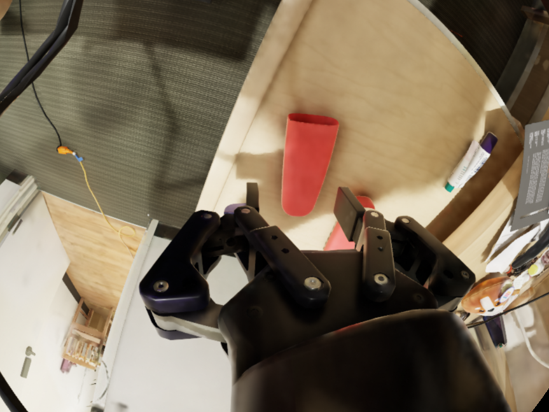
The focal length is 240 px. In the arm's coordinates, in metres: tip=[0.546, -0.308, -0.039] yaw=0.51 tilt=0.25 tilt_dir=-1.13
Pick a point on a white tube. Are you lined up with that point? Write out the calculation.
White tube: at (455, 177)
Going straight down, the gripper lands at: (291, 162)
Error right in the image ≈ 0.200 m
Error up in the image ≈ -0.004 m
Image right, in the arm's axes = (cos(yaw), sin(yaw)) = (cos(0.51), sin(0.51)) = (0.873, 0.488)
Image up, in the arm's axes = (-sin(yaw), cos(yaw)) = (-0.488, 0.873)
Move = error right × image right + error up × image up = 0.200 × (0.873, 0.488) + (-0.004) × (-0.488, 0.873) = (0.177, 0.094) m
New position = tip + move = (0.546, -0.308) + (0.177, 0.094) = (0.723, -0.214) m
Length of the move = √(0.177² + 0.094²) = 0.200 m
Lined up (within 0.02 m)? 0.200 ≥ 0.02, so no
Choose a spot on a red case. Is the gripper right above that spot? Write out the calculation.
Red case: at (309, 135)
Going straight down, the gripper lands at: (291, 162)
Error right in the image ≈ 0.011 m
Error up in the image ≈ 0.026 m
Image right, in the arm's axes = (cos(yaw), sin(yaw)) = (cos(0.51), sin(0.51)) = (0.873, 0.488)
Image up, in the arm's axes = (-sin(yaw), cos(yaw)) = (-0.488, 0.873)
Move = error right × image right + error up × image up = 0.011 × (0.873, 0.488) + 0.026 × (-0.488, 0.873) = (-0.003, 0.028) m
New position = tip + move = (0.546, -0.308) + (-0.003, 0.028) = (0.543, -0.280) m
Length of the move = √((-0.003)² + 0.028²) = 0.028 m
Lined up (within 0.02 m)? 0.028 ≥ 0.02, so no
